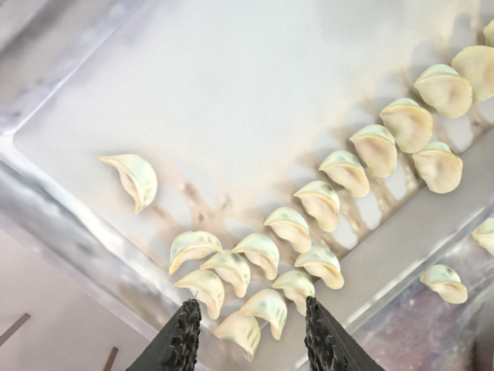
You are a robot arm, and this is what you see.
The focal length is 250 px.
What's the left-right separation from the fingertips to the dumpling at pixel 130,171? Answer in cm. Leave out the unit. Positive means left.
9.1

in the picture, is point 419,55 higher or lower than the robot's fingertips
higher

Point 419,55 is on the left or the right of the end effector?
right

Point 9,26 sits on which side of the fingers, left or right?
left

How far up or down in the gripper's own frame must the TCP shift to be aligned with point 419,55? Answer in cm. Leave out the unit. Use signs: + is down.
-10.1

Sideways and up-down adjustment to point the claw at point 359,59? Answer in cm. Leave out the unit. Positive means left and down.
[-9.7, -9.8]

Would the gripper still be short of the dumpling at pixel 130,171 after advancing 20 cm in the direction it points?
no

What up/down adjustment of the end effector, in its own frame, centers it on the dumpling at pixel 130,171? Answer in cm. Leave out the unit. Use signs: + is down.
-1.7

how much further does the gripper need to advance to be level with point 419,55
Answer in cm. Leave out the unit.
18.4

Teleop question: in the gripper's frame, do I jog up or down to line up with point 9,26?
up

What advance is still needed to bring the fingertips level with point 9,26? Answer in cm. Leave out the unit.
10.7

